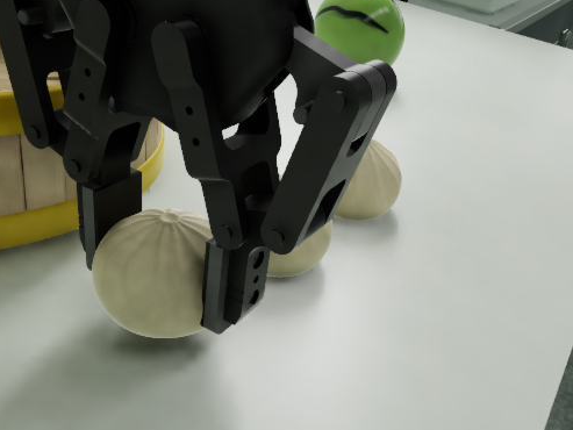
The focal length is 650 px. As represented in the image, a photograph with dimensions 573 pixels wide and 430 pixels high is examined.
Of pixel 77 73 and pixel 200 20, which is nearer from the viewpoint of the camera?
pixel 200 20

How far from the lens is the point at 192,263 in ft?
0.73

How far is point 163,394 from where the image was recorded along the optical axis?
228mm

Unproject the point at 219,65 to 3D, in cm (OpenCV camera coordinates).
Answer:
(-1.8, -4.1, 18.4)

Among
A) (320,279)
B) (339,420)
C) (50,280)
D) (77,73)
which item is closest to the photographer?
(77,73)

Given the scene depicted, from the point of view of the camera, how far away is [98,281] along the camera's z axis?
0.746 feet

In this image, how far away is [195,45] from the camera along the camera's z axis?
0.18 metres

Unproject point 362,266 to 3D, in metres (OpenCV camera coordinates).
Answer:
(0.036, 0.025, 0.310)

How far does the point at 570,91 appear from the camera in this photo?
61.5 cm

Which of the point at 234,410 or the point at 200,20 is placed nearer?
the point at 200,20

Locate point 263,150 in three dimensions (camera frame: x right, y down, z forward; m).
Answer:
(-0.007, -0.020, 0.208)

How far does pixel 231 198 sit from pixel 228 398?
0.08 metres

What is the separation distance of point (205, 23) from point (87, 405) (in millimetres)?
129

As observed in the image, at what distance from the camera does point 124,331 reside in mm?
254

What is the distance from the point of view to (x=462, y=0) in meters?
1.23

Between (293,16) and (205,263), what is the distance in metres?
0.08

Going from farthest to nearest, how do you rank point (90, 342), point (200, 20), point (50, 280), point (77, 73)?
point (50, 280)
point (90, 342)
point (77, 73)
point (200, 20)

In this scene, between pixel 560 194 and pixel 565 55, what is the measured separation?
400 mm

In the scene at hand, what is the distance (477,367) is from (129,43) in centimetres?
17.6

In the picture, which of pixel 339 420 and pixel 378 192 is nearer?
pixel 339 420

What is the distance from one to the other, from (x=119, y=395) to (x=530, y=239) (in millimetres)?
235

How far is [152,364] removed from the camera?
9.46 inches

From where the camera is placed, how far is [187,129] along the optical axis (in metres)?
0.19
